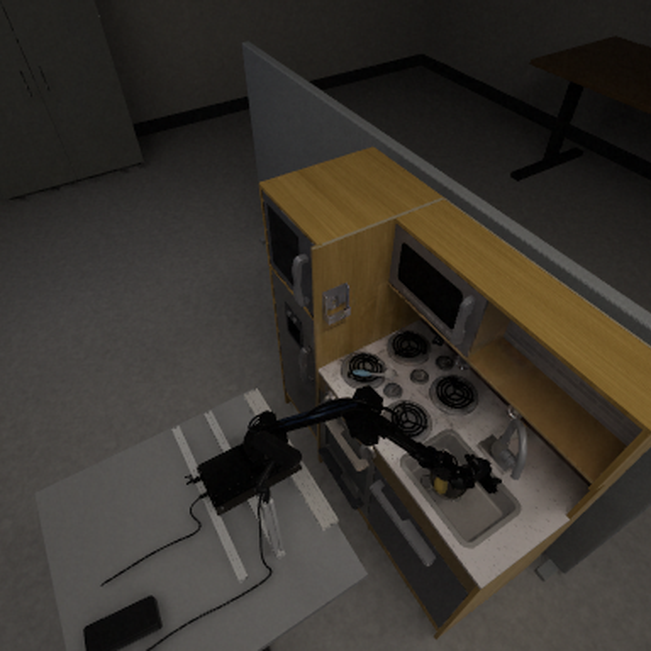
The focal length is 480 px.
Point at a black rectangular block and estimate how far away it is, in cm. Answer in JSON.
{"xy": [143, 612], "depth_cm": 90.5}
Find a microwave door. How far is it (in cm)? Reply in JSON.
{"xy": [455, 306], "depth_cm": 111.0}
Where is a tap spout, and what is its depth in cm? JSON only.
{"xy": [517, 467], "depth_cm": 103.9}
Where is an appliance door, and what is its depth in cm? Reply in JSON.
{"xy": [278, 229], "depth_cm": 128.1}
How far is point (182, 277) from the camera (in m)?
2.598
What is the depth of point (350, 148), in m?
1.670
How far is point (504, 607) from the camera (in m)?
1.532
